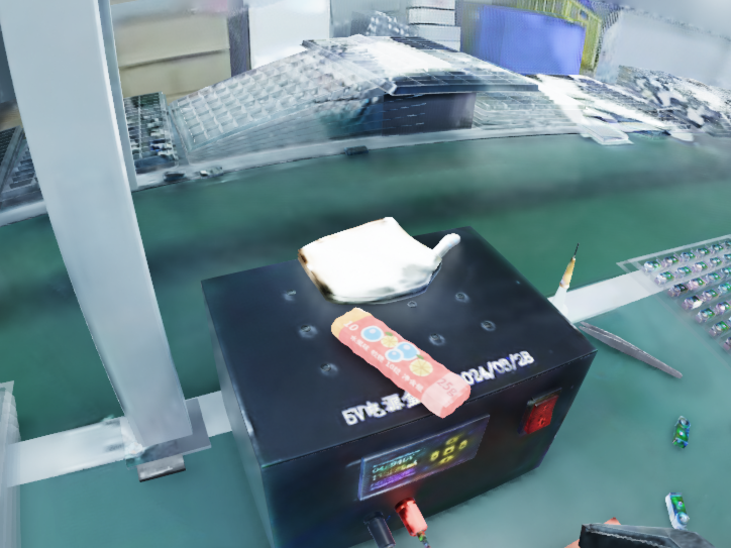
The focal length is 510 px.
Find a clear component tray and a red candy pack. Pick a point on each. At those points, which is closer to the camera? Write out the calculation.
Clear component tray: pixel (692, 281), depth ≈ 51.3 cm
Red candy pack: pixel (426, 375), depth ≈ 24.0 cm
Comparison: 24.0 < 51.3
Closer to the camera: red candy pack
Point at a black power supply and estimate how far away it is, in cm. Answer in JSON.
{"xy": [309, 482], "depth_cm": 23.6}
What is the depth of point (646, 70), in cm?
128.8
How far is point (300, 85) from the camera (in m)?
0.794
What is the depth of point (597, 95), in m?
1.133
